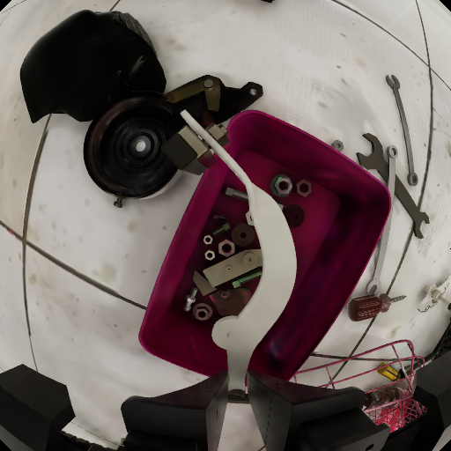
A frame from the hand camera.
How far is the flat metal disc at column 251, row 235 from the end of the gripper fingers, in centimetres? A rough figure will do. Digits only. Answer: 12
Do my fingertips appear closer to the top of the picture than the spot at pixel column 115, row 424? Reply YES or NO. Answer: YES.
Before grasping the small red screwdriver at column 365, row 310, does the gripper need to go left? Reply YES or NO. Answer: NO.
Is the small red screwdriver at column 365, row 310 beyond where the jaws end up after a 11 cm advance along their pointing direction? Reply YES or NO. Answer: NO.
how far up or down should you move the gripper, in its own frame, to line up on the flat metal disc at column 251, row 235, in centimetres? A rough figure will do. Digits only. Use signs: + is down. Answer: -10
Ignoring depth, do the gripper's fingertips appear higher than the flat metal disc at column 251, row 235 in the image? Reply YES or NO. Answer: NO.
